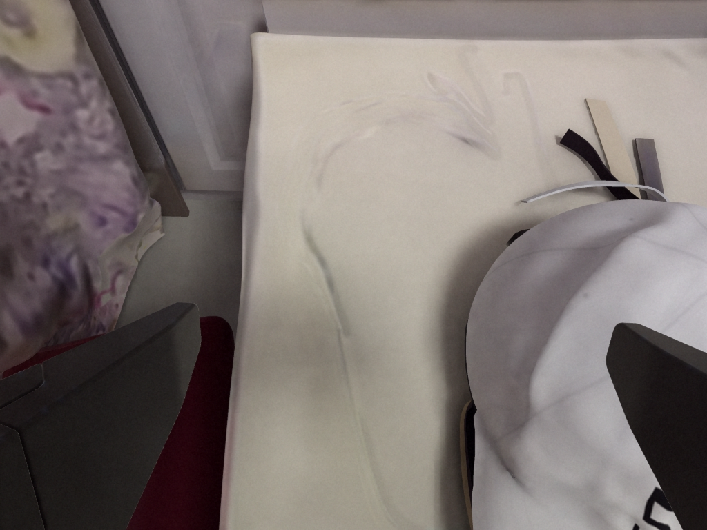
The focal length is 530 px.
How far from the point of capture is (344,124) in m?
0.463

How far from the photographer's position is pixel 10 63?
46.7cm

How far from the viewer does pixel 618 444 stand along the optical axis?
234mm

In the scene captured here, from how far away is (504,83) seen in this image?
0.488 metres

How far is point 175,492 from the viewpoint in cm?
51.3

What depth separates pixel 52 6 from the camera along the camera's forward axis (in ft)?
1.431

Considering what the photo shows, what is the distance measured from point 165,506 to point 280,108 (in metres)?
0.393

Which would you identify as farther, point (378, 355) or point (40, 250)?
point (40, 250)

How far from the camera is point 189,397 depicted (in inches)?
21.72

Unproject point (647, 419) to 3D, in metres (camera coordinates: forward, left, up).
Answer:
(0.096, -0.054, -0.028)

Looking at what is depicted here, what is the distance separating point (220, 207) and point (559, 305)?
32.73 inches

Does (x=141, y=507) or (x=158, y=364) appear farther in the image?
(x=141, y=507)

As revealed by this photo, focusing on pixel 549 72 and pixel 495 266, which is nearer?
pixel 495 266

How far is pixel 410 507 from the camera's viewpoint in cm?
33.3

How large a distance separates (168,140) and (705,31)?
698mm

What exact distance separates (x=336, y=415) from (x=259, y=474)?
61 millimetres

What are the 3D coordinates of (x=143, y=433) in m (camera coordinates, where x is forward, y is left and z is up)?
(0.088, 0.035, -0.028)
